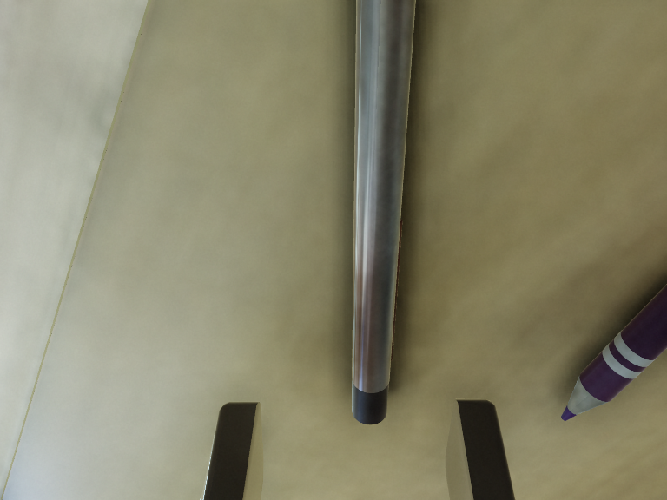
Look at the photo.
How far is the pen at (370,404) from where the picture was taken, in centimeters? 12.7 cm
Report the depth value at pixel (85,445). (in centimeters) 15.1 cm
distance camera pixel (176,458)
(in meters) 0.154 m
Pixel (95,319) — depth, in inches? 4.9 in
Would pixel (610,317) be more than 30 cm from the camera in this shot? No
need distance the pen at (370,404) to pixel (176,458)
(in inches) 2.3 in
